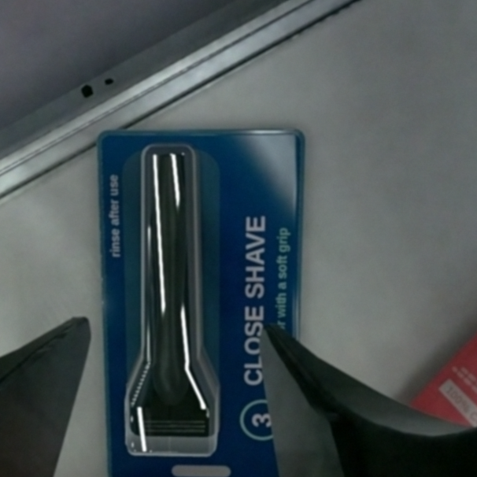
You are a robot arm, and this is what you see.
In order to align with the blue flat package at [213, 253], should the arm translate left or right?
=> right
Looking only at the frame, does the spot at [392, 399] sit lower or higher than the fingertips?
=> lower
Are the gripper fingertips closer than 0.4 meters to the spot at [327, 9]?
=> yes
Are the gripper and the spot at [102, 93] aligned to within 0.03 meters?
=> no
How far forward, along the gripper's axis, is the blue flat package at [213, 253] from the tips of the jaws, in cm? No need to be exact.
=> 6
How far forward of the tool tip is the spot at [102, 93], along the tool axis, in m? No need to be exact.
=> 0.15
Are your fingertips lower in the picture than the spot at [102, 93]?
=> yes
